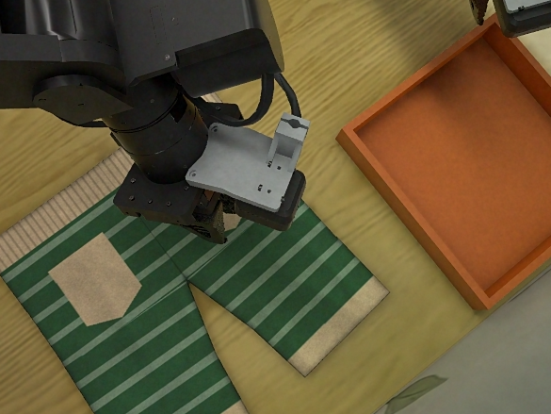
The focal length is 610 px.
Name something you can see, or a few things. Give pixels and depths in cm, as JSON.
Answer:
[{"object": "box", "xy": [450, 171], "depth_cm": 65.4}]

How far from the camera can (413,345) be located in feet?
2.051

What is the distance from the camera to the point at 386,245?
64.0 centimetres

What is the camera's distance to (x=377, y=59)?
673 millimetres

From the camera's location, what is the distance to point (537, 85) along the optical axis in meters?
0.657

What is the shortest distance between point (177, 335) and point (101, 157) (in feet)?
0.653

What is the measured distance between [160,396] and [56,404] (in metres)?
0.101

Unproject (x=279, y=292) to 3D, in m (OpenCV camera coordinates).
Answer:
(0.004, 0.087, 0.618)

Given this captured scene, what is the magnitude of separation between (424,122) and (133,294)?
35.6cm

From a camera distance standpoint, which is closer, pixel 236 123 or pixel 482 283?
pixel 236 123

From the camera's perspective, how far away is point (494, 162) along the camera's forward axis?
65.9 centimetres

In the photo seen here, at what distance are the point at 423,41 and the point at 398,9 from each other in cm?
4.6

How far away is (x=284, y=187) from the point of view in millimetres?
408

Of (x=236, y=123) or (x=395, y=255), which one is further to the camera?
(x=395, y=255)

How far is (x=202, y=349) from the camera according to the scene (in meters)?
0.604

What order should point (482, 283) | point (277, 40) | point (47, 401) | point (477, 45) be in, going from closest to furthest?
point (277, 40) → point (47, 401) → point (482, 283) → point (477, 45)

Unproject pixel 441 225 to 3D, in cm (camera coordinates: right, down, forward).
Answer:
(17.4, 2.0, 64.3)

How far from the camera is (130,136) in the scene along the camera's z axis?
0.391m
